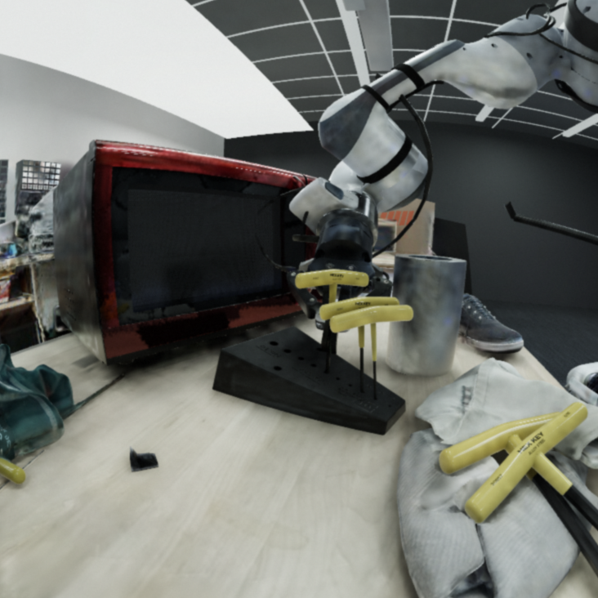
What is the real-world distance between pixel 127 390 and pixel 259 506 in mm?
229

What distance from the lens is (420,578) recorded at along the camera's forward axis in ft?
0.36

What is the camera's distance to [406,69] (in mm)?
321

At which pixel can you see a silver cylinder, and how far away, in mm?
[435, 338], 381 mm

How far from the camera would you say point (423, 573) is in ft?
0.37

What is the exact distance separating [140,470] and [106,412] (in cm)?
10.7

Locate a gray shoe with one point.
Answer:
(484, 327)

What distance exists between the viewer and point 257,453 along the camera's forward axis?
0.25 m

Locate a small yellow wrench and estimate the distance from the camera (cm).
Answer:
(315, 278), 30.7 cm

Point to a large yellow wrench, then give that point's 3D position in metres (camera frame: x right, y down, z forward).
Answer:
(507, 472), at (0.134, 0.112, 0.155)

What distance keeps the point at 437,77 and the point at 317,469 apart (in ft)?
1.53

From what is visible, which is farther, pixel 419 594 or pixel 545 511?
pixel 545 511

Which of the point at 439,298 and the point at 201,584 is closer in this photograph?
the point at 201,584

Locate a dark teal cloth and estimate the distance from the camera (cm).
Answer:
(21, 405), 20.0 cm

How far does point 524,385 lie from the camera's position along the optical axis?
266mm

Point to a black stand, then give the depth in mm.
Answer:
(256, 367), 334 mm

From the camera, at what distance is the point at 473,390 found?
0.29 meters

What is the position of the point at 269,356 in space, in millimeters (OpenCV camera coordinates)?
(-33, 65, 359)

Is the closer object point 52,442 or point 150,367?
point 52,442

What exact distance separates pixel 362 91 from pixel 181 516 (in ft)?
1.60

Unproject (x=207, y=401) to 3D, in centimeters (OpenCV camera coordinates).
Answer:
(-9.9, 11.2, 32.9)

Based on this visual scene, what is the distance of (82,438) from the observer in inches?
9.15

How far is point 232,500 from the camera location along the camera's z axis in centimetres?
19.4
